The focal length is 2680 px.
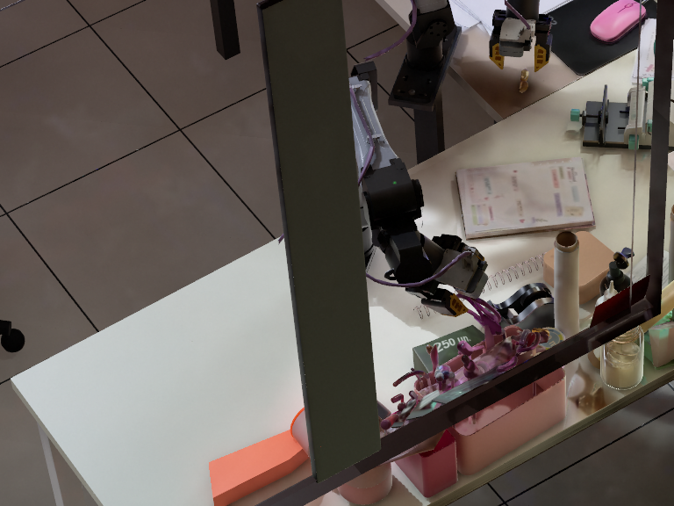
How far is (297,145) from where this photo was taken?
3.34 metres

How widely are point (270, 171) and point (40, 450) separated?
0.85 metres

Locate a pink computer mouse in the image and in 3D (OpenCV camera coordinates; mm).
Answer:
(612,18), at (492, -420, 4795)

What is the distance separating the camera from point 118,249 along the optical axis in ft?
18.21

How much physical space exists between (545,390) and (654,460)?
3.306ft

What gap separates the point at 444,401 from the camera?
13.122ft

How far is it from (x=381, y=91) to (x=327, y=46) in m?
2.56

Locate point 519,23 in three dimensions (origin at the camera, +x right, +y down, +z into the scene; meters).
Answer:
(0.316, -0.397, 4.637)

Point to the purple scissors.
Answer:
(489, 334)

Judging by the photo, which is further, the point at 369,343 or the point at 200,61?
the point at 200,61

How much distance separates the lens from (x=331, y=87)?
10.857 feet

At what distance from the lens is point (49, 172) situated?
571.6 centimetres

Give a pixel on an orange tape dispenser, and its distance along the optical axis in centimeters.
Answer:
(227, 475), 414.9 centimeters

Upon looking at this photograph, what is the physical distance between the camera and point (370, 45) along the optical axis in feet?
19.42

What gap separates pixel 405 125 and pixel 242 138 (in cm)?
35.1

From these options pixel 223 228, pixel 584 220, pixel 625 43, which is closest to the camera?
pixel 584 220

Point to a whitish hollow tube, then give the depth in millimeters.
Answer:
(562,314), 4243 millimeters

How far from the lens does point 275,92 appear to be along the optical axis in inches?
128.28

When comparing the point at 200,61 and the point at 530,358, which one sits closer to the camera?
the point at 530,358

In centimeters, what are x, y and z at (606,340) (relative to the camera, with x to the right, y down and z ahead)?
(40.6, 13.2, 404.0)

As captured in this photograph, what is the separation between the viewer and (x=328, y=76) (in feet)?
10.81
